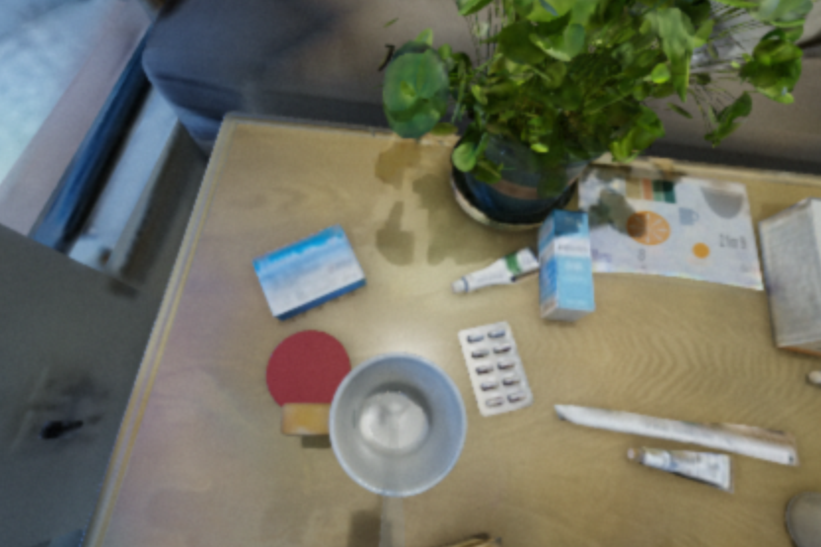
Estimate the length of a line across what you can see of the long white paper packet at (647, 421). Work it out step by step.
True size ≈ 23.6 cm
Endpoints: (559, 404), (797, 450)
Size in pixels = √((797 - 559)² + (450 - 404)²) = 242 px
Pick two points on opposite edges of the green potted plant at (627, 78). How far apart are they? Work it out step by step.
True size ≈ 29.0 cm
Endpoints: (385, 78), (799, 78)
Size in pixels = 799 - 385 = 414 px
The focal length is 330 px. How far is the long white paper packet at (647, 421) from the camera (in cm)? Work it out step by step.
Distance from the camera = focal length · true size / size in pixels = 330 · 23.6 / 242 = 32.2 cm
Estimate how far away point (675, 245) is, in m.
0.388
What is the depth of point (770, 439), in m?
0.328
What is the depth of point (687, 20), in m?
0.205
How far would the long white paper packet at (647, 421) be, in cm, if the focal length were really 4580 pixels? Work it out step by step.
Distance from the camera = focal length · true size / size in pixels = 4580 · 23.6 / 242 = 446.6 cm
